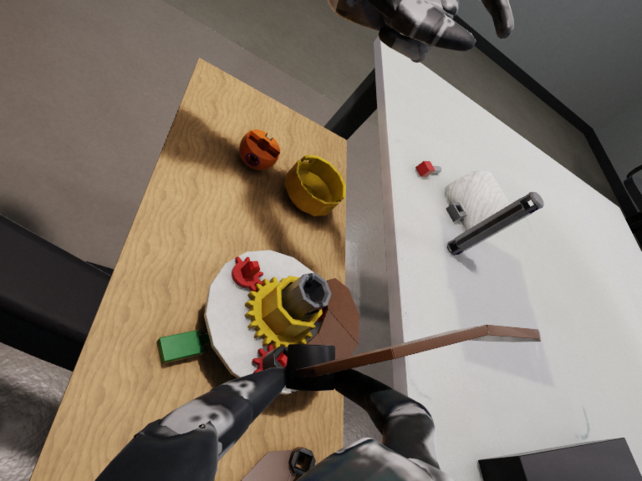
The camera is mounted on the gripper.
Question: Estimate the distance between the camera and the orange rounded hub located at [253, 157]. Give it in m.
Answer: about 0.472m

Question: Estimate the distance between the camera and the spot at pixel [34, 402]. Give it in m.
Answer: about 0.795m

Question: Estimate the distance between the camera and the blade located at [303, 371]. Give it in m.
Answer: about 0.154m

Question: Estimate the distance between the camera and the bowl located at [312, 189]. Give it in m.
Answer: about 0.523m

Question: Estimate the distance between the camera and the dark grey octagonal rod located at [480, 233]. Give it in m.
Answer: about 0.438m

Question: Estimate the distance between the camera and the spot at pixel [456, 437]. Give it in m.
Answer: about 0.342m

